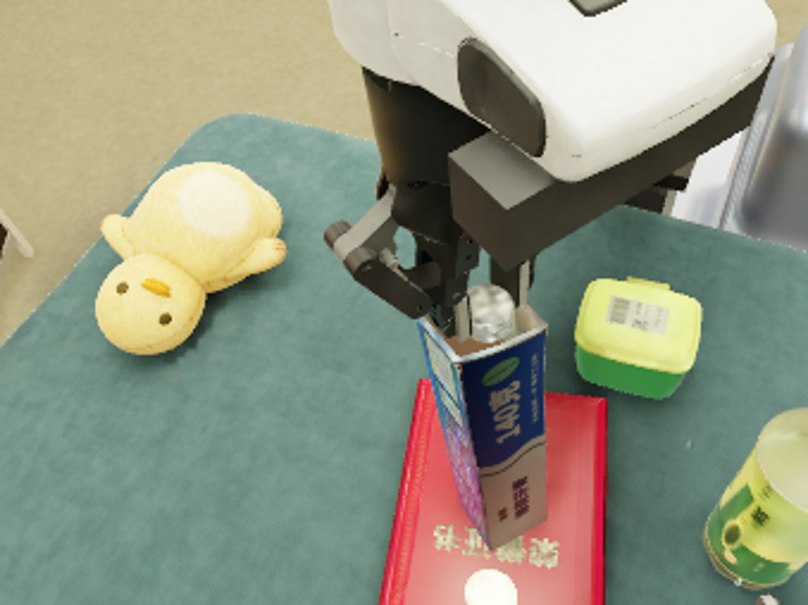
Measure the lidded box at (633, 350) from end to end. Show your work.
True span ≈ 9.2 cm
Edge pixels: (625, 392), (648, 281)
Span in pixels = √((648 − 625)² + (392 − 281)²) = 113 px
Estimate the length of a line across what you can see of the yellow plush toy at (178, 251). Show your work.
True span ≈ 19.0 cm
Edge pixels: (98, 316), (259, 186)
Span in pixels = √((259 − 98)² + (316 − 186)²) = 207 px
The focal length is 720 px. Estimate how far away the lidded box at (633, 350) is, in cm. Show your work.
Distance = focal length × true span ÷ span in pixels = 720 × 9.2 ÷ 113 = 58.6 cm
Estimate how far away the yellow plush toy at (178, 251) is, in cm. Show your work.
Distance = focal length × true span ÷ span in pixels = 720 × 19.0 ÷ 207 = 66.1 cm
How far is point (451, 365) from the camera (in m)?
0.367
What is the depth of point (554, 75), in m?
0.161
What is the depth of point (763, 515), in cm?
41.1
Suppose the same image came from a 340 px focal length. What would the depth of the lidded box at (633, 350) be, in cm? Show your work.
Distance = focal length × true span ÷ span in pixels = 340 × 9.2 ÷ 113 = 27.7 cm
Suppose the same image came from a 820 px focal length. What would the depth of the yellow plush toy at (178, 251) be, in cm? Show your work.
Distance = focal length × true span ÷ span in pixels = 820 × 19.0 ÷ 207 = 75.3 cm
